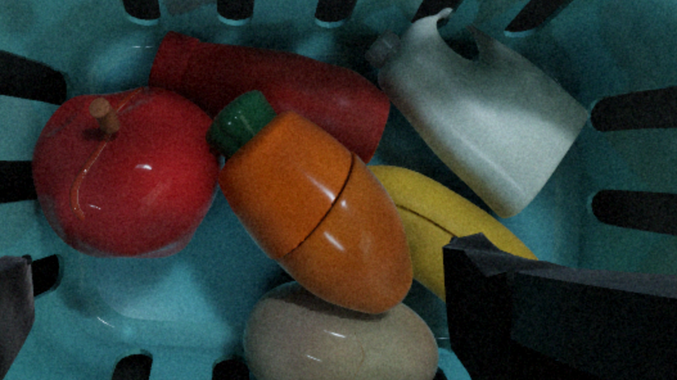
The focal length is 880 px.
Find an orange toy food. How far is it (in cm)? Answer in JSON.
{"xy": [342, 235], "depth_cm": 24.9}
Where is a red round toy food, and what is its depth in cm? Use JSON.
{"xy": [90, 182], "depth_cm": 25.3}
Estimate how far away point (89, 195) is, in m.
0.252
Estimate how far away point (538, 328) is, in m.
0.107
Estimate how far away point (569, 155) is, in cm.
31.2
